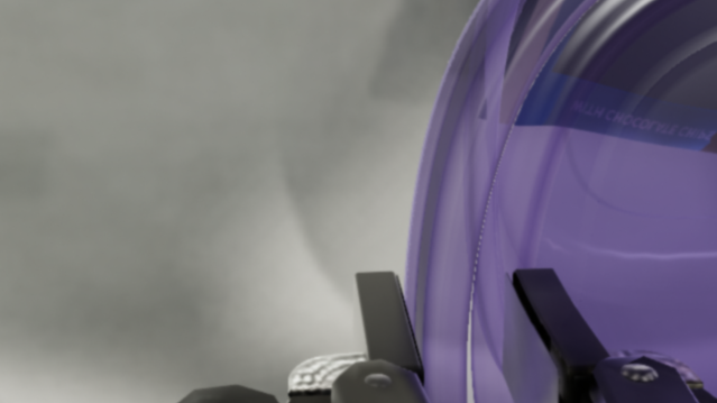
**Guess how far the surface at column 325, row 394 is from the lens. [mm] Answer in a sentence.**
The camera is 134 mm from the surface at column 325, row 394.

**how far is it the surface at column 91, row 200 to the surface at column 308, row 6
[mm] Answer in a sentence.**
My estimate is 80 mm.

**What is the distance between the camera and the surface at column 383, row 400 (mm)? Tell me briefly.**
120 mm from the camera.

